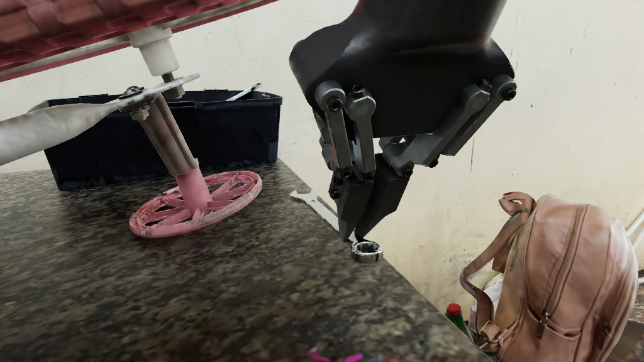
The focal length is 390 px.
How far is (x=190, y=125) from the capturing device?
525 millimetres

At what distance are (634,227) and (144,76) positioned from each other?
171.0 cm

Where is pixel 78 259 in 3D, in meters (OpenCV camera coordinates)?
(-0.204, 0.066, 0.328)

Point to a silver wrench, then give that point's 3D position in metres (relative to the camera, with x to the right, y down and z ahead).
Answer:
[364,255], at (0.023, 0.040, 0.208)

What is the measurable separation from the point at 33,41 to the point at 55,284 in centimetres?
21.2

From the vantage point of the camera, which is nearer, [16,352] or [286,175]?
[16,352]

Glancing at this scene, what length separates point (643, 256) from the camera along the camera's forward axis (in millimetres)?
1597

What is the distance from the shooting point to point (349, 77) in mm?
139

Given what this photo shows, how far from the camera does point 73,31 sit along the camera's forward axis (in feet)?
0.501

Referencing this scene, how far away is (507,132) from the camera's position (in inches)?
45.46

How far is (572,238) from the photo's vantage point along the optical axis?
631 mm

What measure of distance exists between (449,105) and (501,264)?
772mm

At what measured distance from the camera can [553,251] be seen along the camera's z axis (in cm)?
63.1

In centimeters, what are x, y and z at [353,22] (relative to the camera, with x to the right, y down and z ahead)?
(1.1, -5.6, 13.8)

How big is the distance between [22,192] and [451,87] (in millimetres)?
535

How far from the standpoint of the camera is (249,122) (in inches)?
22.08

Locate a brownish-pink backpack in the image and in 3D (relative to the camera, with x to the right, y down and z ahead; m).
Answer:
(582, 251), at (0.415, 0.113, 0.623)

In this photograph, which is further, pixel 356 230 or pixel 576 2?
pixel 576 2

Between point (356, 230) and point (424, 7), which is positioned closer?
point (424, 7)
